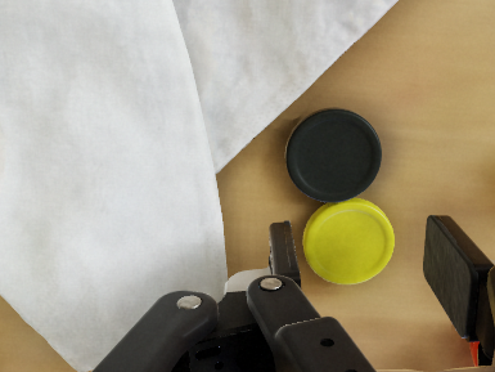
> Horizontal and vertical move so the jaws point at the yellow disc @ [347, 256] (cm)?
0.0 cm left, 1.2 cm down
> What distance along the pointing axis separates the jaws from the yellow disc @ [347, 256] (cm)?
1.4 cm
> you need to point at the black disc @ [333, 139] - up or down in your camera picture?
1) down
2) up
2
> How far across, left or right, is the black disc @ [333, 139] from the jaws (cm)?
0.6 cm left
> How far past the fingertips, in the pointing direction, is the black disc @ [333, 139] (cm)?
1.5 cm
